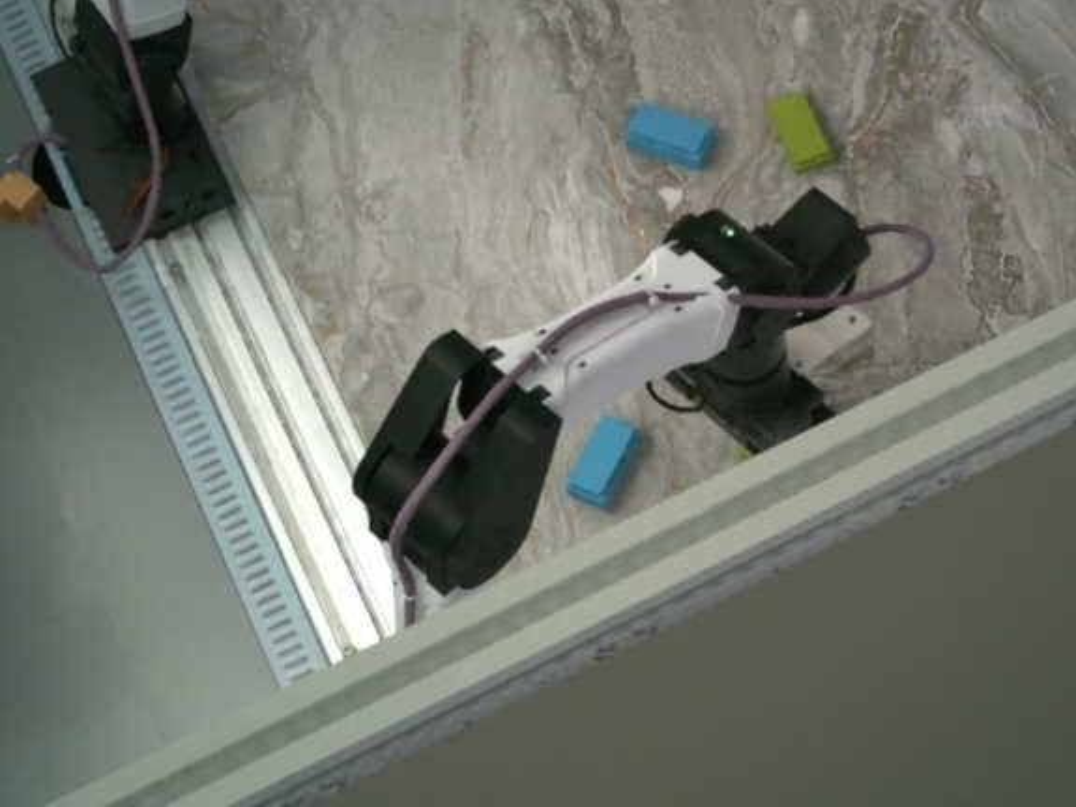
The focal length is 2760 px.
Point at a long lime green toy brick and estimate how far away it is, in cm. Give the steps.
Location: (786, 117)
Endpoints: (784, 97), (816, 168)
Span in the image = √((816 − 784)² + (168 − 97)²) = 78 px
Actual span ≈ 6.3 cm
Depth = focal length × actual span / span in the image = 2760 × 6.3 / 78 = 222.9 cm
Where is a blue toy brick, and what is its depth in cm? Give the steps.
Location: (588, 484)
Endpoints: (583, 501), (625, 423)
Span in the image = √((625 − 583)² + (501 − 423)²) = 89 px
Actual span ≈ 6.5 cm
Depth = focal length × actual span / span in the image = 2760 × 6.5 / 89 = 201.6 cm
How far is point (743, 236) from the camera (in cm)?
174.0
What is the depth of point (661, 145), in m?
2.127
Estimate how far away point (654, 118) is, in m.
2.131
